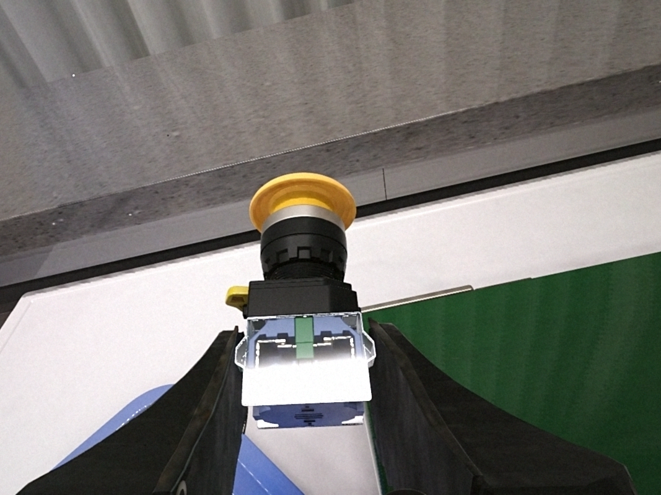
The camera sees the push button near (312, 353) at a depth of 10 cm.
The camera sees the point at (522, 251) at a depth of 34 cm.
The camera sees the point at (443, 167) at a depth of 41 cm.
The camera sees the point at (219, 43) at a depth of 75 cm.
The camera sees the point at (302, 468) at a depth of 24 cm.
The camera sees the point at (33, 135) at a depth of 53 cm.
